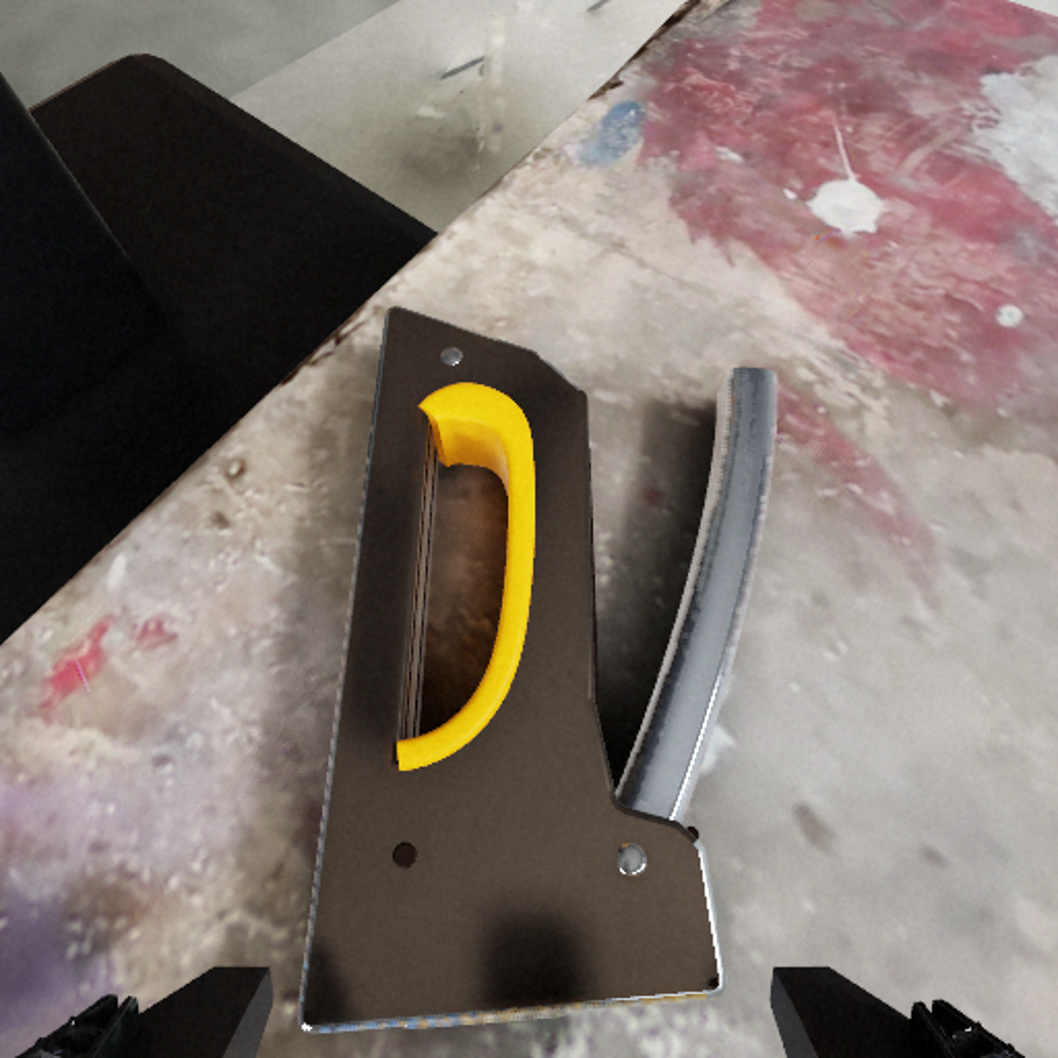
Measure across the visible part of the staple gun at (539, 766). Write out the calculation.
Real span ≈ 13.6 cm
Opposite edges: (508, 1020), (586, 397)
Span in pixels = √((586 - 508)² + (1020 - 397)²) = 628 px
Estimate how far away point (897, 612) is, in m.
0.18
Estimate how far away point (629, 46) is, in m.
1.04
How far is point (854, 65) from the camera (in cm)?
27.5
